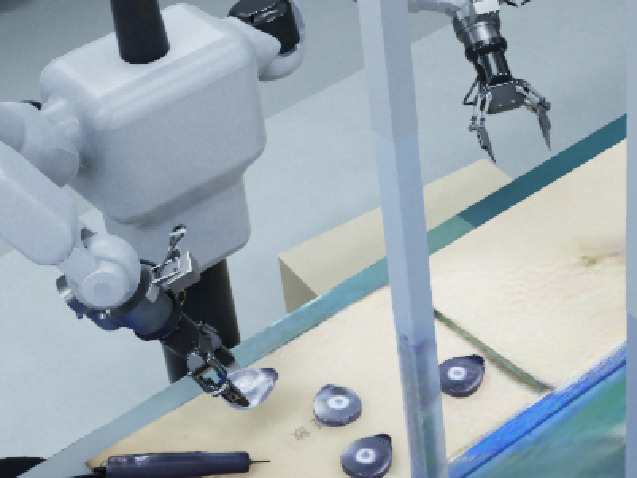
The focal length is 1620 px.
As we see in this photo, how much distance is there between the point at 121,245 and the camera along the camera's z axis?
2109 millimetres

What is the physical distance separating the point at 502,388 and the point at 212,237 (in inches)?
19.99

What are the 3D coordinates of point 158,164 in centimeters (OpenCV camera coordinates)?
(-23.0, -10.7, 234.0)

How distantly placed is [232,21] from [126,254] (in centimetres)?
48.7

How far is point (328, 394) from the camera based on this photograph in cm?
235.2

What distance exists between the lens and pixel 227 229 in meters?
2.518

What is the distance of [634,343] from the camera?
1576 mm

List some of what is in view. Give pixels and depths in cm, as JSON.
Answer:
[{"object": "grey metal post", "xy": [426, 399], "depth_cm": 208.9}, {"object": "black electric screwdriver", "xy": [158, 470], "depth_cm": 225.8}]

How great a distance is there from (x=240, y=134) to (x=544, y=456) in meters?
0.650

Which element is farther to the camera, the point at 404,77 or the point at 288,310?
the point at 288,310

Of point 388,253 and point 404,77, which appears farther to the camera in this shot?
point 388,253

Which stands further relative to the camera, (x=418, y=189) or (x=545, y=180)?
(x=545, y=180)

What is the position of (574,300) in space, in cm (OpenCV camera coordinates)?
(39.2, 9.5, 247.5)

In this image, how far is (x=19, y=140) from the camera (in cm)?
218.9

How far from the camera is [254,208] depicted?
13.104 feet

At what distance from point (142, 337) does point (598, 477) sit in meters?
0.643

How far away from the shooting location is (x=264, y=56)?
2428 millimetres

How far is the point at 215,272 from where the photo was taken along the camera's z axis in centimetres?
256.8
